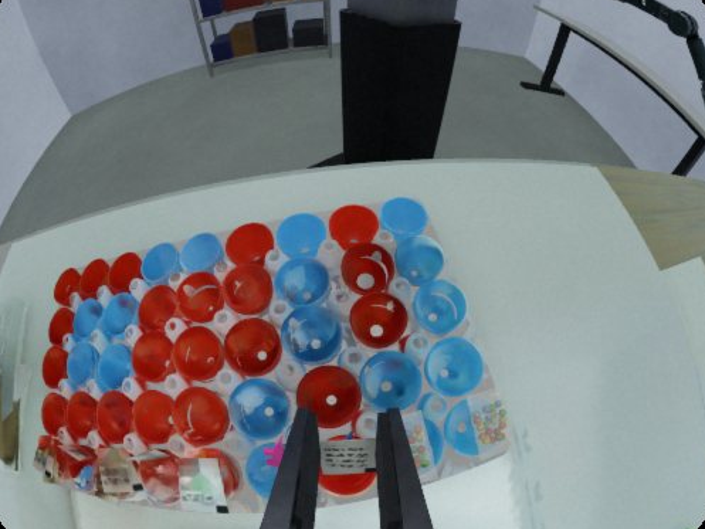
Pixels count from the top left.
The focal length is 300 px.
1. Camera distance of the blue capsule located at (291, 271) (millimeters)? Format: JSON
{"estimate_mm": 171}
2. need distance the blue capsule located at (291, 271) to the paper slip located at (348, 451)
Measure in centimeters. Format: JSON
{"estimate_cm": 10.4}
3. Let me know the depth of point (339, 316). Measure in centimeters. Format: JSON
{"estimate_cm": 15.4}
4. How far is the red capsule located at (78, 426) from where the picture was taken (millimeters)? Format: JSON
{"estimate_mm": 113}
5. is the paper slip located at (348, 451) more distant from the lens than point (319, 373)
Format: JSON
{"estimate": false}
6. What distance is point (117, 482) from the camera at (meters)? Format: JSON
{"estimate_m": 0.090}
